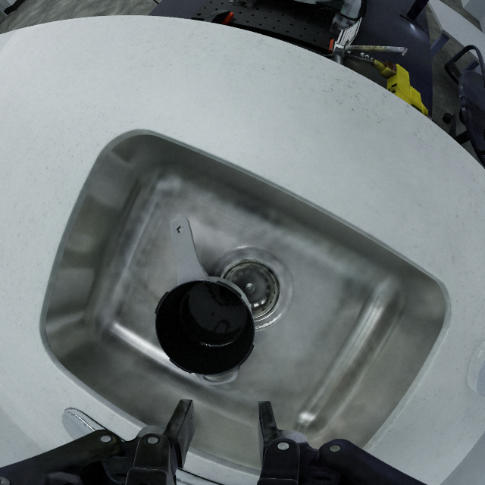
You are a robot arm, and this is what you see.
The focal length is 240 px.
Sideways and up-down adjustment to point the claw at the sink drain strainer @ <246, 282>?
A. 2 cm to the right / 6 cm up
B. 2 cm to the right / 6 cm down
-> A
fingers -> point <133, 314>: lateral, vertical, depth?
A. 16 cm to the left / 1 cm up / 22 cm forward
B. 16 cm to the right / 1 cm up / 22 cm forward
-> A
How far off is point <327, 204> from the fingertips in each gripper direction?
A. 8 cm to the right / 13 cm up / 5 cm forward
B. 8 cm to the left / 13 cm down / 5 cm forward
C. 8 cm to the left / 13 cm up / 5 cm forward
D. 8 cm to the right / 13 cm down / 5 cm forward
-> A
Say how far the tool tip is from the black pot @ <210, 336>.
A. 13 cm
B. 7 cm
C. 22 cm
-> C
Distance from the end of the fingers to point <474, 170>, please.
A. 59 cm
B. 32 cm
C. 18 cm
D. 108 cm
-> B
From the camera, how far is the sink drain strainer @ <246, 282>?
A. 36 cm
B. 19 cm
C. 10 cm
D. 70 cm
-> A
